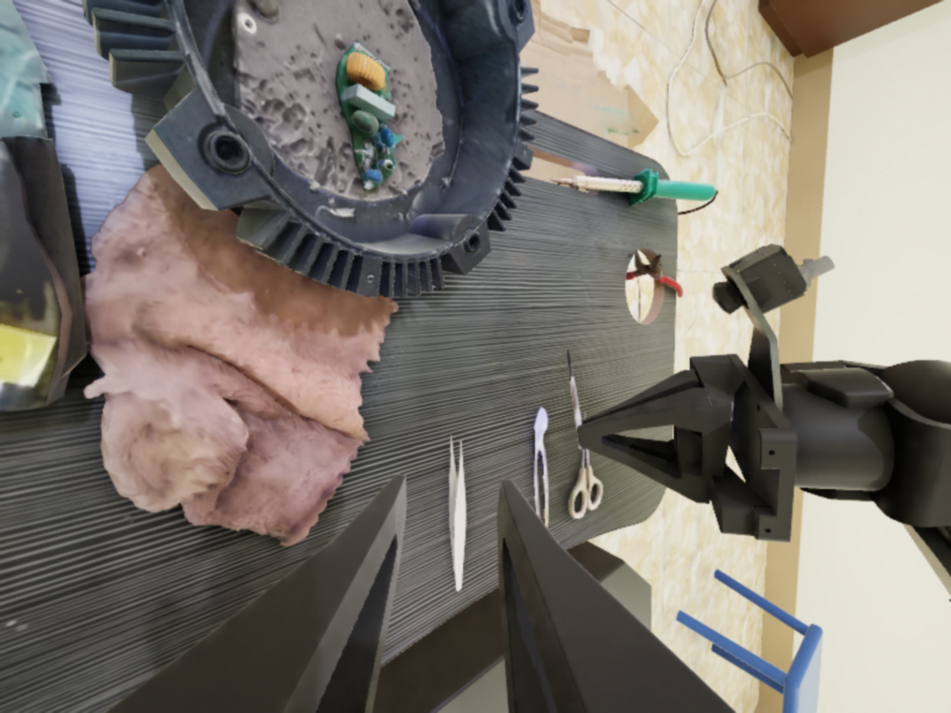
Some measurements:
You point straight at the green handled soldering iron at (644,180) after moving 6.5 in right and 3.2 in up.
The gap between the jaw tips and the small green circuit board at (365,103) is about 6.5 in.
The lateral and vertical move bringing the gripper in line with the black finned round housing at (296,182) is 2.8 in left and 3.2 in up.
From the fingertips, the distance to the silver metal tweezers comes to 6.9 in.
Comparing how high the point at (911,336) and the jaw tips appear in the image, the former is higher.
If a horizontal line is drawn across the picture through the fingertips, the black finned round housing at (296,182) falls above it.
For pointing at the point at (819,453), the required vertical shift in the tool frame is down.
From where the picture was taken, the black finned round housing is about 6.5 in away.
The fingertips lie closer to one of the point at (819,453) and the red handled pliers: the point at (819,453).
